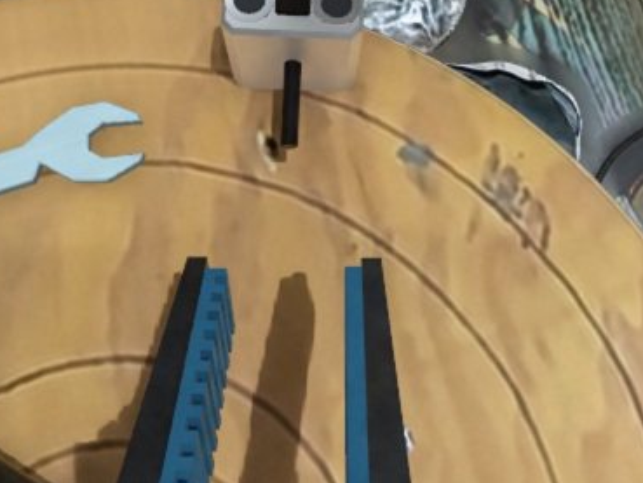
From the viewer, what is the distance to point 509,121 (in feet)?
0.67

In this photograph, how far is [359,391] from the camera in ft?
0.34

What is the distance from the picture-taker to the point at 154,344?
0.624 ft

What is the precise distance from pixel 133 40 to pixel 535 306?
0.14 meters

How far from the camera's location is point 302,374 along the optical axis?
0.19 m

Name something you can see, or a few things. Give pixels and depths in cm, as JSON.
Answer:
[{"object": "black cable", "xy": [619, 149], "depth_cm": 35.8}, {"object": "white block", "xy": [270, 27], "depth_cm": 16.9}]

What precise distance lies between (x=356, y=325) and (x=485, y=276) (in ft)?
0.30

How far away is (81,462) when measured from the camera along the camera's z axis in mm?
184

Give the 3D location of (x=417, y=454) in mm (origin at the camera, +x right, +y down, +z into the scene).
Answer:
(25, 56, 186)

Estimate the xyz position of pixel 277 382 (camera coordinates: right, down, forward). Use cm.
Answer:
(-1.2, 3.7, 18.9)

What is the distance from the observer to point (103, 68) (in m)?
0.20

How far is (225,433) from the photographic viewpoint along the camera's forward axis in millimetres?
186

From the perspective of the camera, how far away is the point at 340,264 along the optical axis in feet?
0.64

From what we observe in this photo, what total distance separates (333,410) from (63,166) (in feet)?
0.33

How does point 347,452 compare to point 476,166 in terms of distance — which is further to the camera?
point 476,166

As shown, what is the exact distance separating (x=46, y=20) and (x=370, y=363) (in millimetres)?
159

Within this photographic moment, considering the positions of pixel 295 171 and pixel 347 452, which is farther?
pixel 295 171
